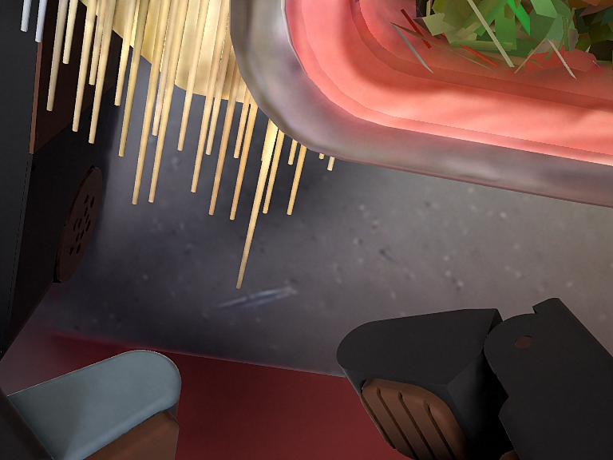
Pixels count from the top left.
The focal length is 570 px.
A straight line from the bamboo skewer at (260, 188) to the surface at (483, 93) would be 7.6 cm long.
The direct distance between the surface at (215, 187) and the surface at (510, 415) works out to 10.3 cm.
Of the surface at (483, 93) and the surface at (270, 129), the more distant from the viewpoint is the surface at (270, 129).
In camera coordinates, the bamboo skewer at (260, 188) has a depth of 15.3 cm.
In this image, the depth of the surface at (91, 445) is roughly 8.0 cm.
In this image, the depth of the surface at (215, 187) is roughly 15.3 cm.
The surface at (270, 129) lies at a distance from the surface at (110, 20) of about 4.5 cm.
